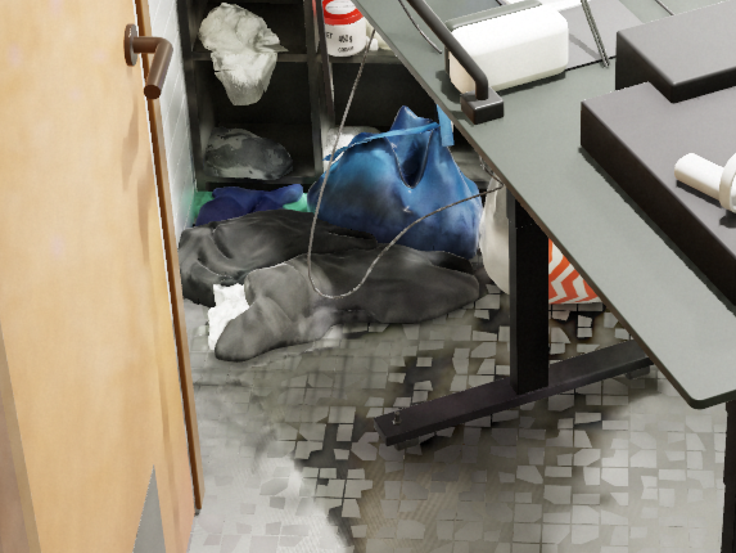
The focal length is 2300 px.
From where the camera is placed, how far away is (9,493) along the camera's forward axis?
2.711 m

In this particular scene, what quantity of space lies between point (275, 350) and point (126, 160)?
1094 millimetres

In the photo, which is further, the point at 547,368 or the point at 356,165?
the point at 356,165

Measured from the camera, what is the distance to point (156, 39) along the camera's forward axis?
3.412 m

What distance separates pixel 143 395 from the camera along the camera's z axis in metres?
3.589

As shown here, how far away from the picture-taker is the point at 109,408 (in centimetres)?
334.0

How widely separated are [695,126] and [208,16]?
1680mm

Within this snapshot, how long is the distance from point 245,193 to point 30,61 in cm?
198.9

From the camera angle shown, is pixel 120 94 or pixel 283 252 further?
pixel 283 252

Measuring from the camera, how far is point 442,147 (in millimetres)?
4564

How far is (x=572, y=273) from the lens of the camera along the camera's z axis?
4464 millimetres

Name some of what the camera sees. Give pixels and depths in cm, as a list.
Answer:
- white cylinder (703, 180): 305.5 cm
- crumpled tissue (234, 306): 449.8 cm
- grey cloth (253, 154): 478.6 cm
- white cloth (244, 84): 464.4 cm
- grey clothes (455, 283): 454.8 cm

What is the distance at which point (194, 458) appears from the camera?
4009mm

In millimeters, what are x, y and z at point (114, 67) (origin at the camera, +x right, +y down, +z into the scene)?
(-367, -303, 3337)

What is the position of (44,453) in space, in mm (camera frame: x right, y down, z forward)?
(-413, 226, 2941)

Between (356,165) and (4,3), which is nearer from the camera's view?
(4,3)

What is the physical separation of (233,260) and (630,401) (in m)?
0.850

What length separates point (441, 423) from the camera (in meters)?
4.159
